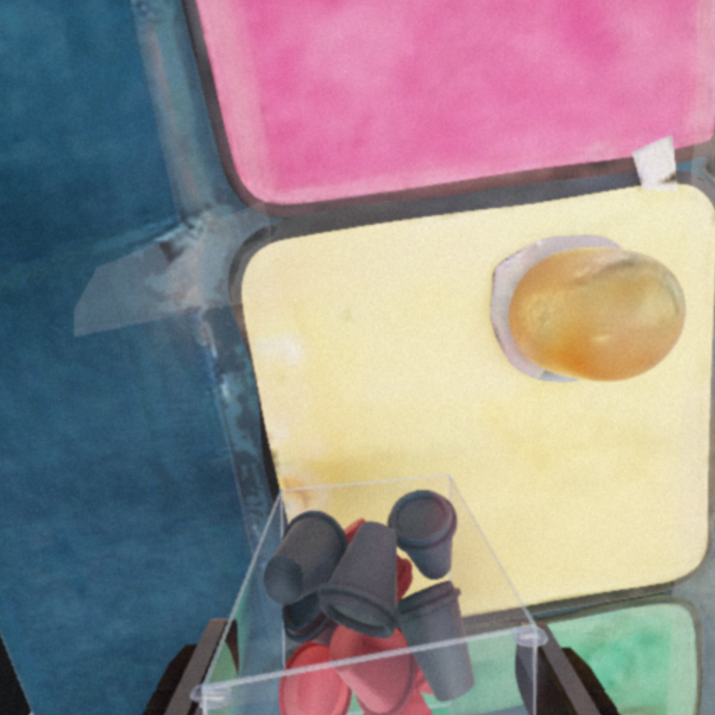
Query: Quick check: fingertips to the pink mat near (599,62), along the approach axis, how far (meters)?
Result: 0.109
Query: Side offset from my fingertips to the pink mat near (599,62) (meters)? Positive means right.
Result: +0.123
